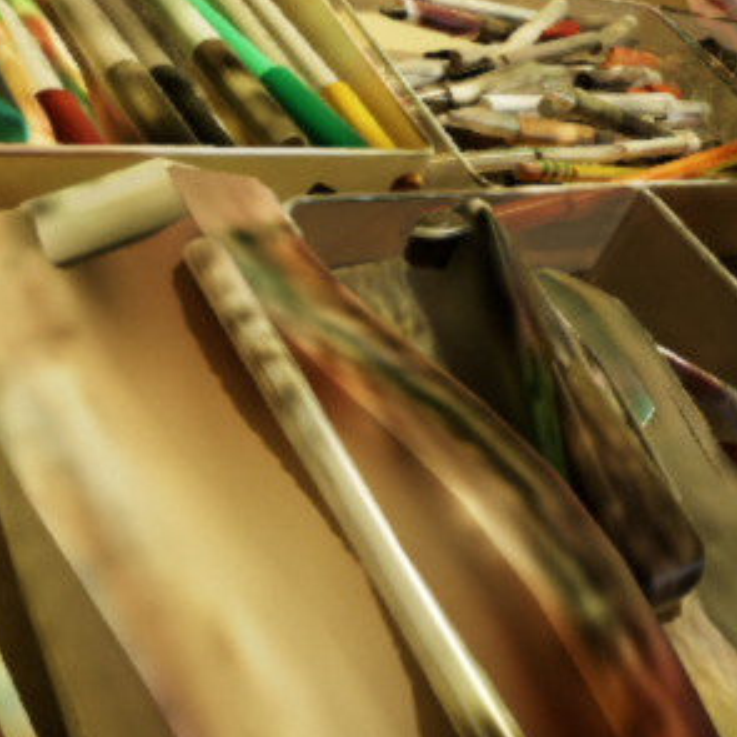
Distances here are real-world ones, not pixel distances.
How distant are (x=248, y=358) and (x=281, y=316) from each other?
0.01m

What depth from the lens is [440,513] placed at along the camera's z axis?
125 mm

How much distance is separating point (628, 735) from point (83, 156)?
0.16m

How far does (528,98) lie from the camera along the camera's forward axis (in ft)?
1.10

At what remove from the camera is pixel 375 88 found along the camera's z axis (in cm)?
27.7

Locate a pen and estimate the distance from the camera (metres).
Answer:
[508,128], 0.302 metres

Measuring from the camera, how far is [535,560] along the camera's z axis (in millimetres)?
121

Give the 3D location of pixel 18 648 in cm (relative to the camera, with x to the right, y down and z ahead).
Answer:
(-6.2, 5.0, 17.5)

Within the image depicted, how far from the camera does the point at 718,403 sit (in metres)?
0.24

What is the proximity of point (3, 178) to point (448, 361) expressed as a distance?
0.10 metres

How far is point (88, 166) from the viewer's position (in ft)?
0.66

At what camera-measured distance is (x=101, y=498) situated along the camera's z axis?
14.2cm

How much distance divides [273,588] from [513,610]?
34 mm

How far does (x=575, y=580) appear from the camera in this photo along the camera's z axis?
121 millimetres

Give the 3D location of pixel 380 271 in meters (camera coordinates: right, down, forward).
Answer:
(0.004, -0.026, 0.233)
